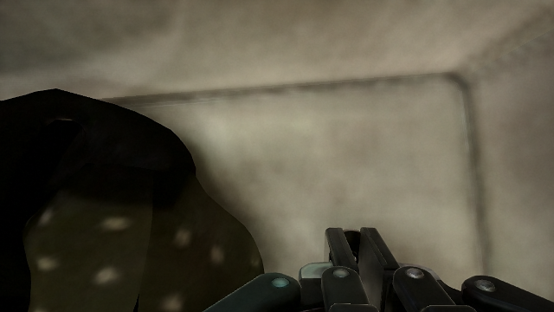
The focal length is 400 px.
How far is pixel (478, 243) from pixel (528, 233)? In cm, please. Number only.
=> 3.3
Need depth of pixel (528, 233) from the camera. In cm, please. Number only.
=> 18.0
What is the distance between the camera and pixel (112, 41)? In cm, please. Number only.
=> 13.6
Range to pixel (478, 243)? In cm, please. Number only.
=> 21.0
Say whether pixel (71, 114) sits closer to the lens than pixel (0, 14) does. Return a boolean.
=> False
